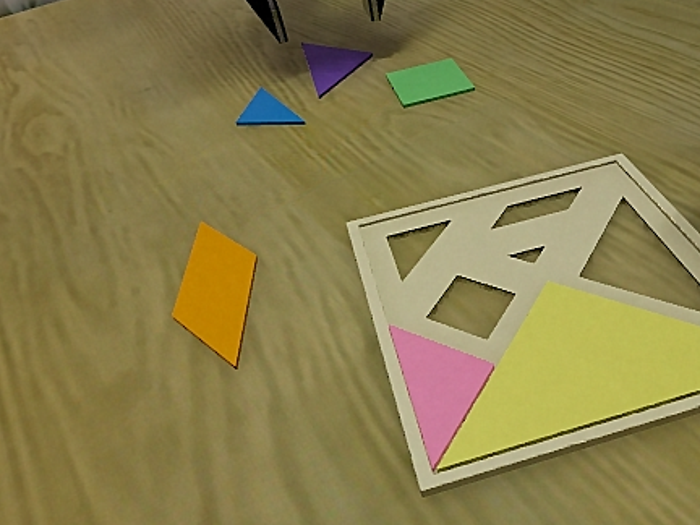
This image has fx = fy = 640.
What distance separates the pink small triangle at (430, 373) from the small blue triangle at (266, 104)? Round it.
0.23 m.
From the camera, how far is the orange parallelogram at (227, 282)? Round it.
0.27 m.
With the tangram board at (571, 250) as zero, what's the depth of the small blue triangle at (266, 104)? Round it.
0.14 m.
Kindly provide the distance between pixel (260, 495) and the purple triangle at (334, 72). Round it.
0.28 m.
What's the camera's distance to the purple triangle at (334, 72)? Round it.
0.40 m.
From the camera's viewpoint, is the yellow triangle at (657, 358) closer in than the green square at (438, 75)?
Yes.
